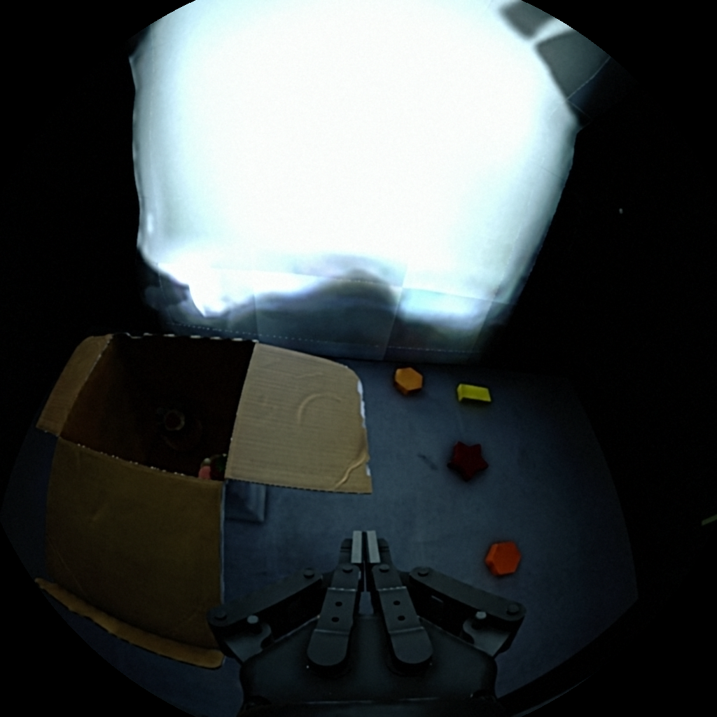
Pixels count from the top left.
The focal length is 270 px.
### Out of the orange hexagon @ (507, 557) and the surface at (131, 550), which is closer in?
the surface at (131, 550)

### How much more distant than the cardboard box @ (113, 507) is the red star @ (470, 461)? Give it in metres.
0.240 m

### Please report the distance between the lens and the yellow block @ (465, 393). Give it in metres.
0.449 m

